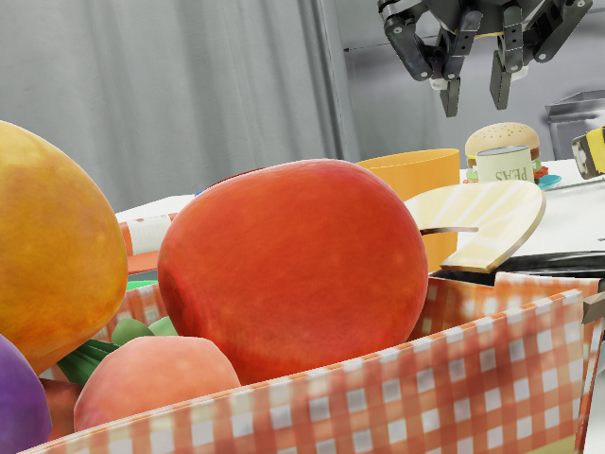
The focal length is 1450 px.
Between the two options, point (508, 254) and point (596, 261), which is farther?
point (596, 261)

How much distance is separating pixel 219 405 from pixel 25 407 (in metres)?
0.057

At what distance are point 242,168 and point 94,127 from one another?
50.4 cm

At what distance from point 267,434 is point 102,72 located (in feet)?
7.021

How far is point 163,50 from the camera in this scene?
8.500 feet

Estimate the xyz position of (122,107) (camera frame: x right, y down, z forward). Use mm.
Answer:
(-307, -204, 2477)

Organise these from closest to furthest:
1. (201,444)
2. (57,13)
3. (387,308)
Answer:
1. (201,444)
2. (387,308)
3. (57,13)

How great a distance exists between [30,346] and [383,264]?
0.107m

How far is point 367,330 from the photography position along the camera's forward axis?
1.435 ft

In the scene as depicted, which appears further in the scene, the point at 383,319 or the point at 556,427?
the point at 383,319

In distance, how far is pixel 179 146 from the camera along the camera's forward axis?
8.567 ft

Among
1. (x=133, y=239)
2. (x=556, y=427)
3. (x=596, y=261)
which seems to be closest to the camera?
(x=556, y=427)

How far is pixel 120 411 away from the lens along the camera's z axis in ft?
1.263

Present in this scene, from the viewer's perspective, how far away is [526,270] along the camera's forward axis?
829mm

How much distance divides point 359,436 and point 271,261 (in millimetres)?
85

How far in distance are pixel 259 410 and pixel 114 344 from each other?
0.452 feet

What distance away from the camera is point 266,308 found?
1.414 ft

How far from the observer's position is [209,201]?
449mm

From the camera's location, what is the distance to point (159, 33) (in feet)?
8.478

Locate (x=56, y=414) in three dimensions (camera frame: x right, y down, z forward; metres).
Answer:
(-0.076, 0.058, 0.446)

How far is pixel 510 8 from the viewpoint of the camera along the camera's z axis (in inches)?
35.31

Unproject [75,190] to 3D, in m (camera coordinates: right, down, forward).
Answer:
(-0.067, -0.011, 0.430)

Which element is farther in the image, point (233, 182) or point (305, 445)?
point (233, 182)
